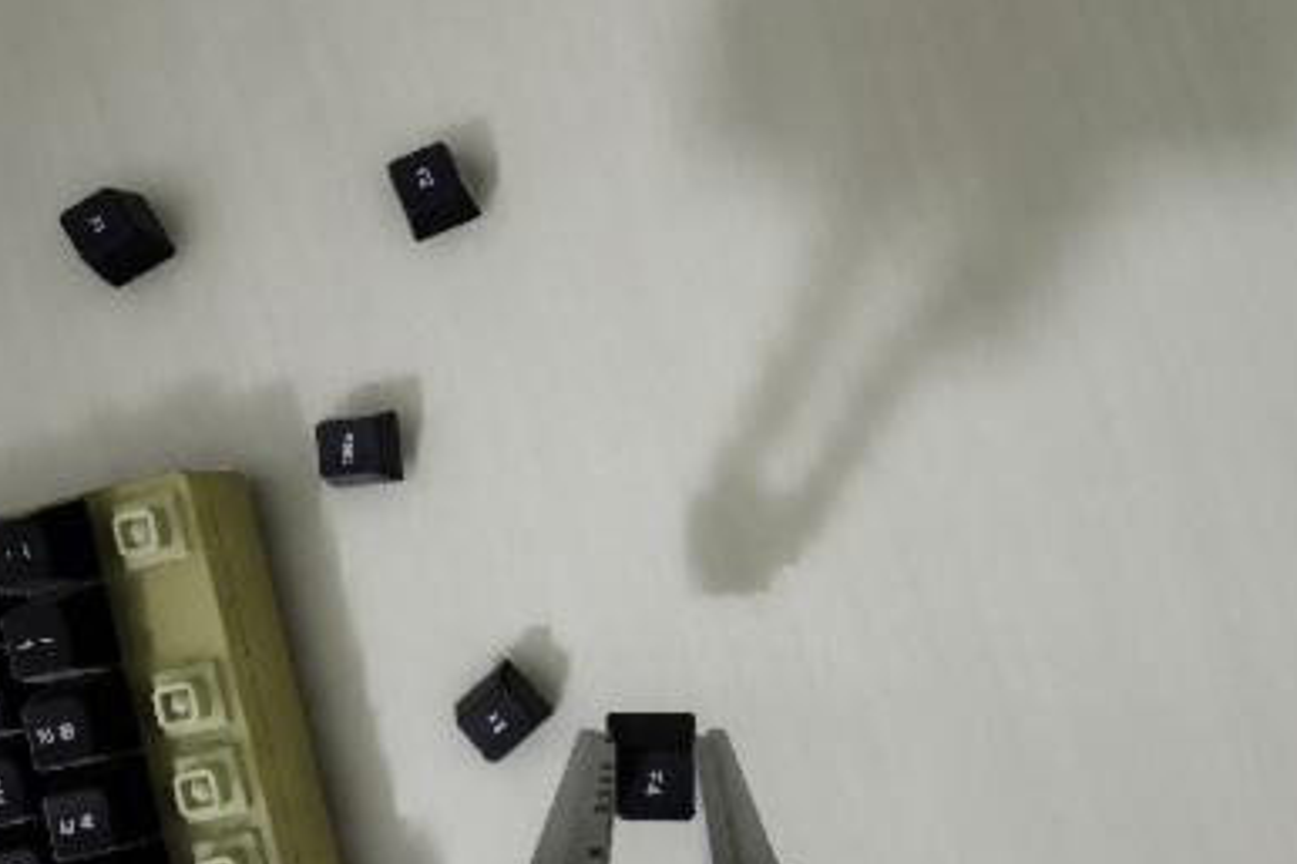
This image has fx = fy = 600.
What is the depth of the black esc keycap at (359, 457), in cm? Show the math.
Actual size ≈ 1.7 cm
Edge pixels: (355, 413), (363, 486)
Size in pixels = √((363 - 355)² + (486 - 413)²) = 73 px
Depth = focal length × actual size / size in pixels = 600 × 1.7 / 73 = 14.0 cm
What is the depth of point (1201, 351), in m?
0.151
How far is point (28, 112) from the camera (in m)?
0.152
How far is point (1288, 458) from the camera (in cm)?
15.0
